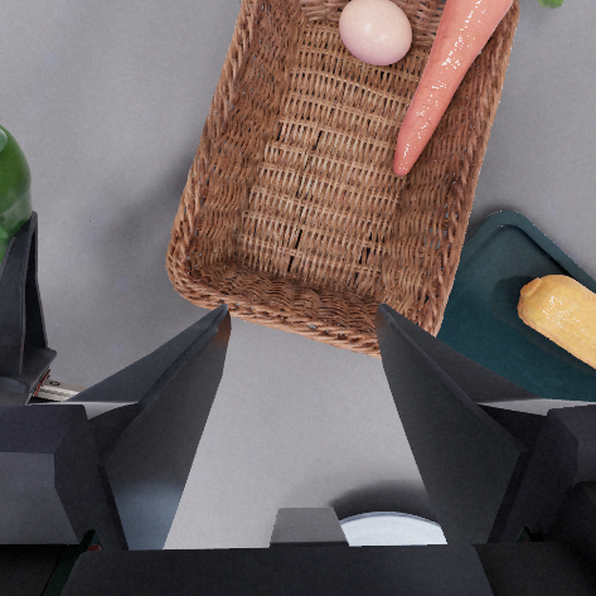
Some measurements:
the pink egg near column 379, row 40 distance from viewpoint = 9.7 inches
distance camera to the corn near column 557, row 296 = 9.9 inches
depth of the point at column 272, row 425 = 12.4 inches
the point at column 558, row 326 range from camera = 10.2 inches
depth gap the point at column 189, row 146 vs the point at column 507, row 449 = 9.4 inches
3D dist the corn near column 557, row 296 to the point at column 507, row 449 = 9.6 inches
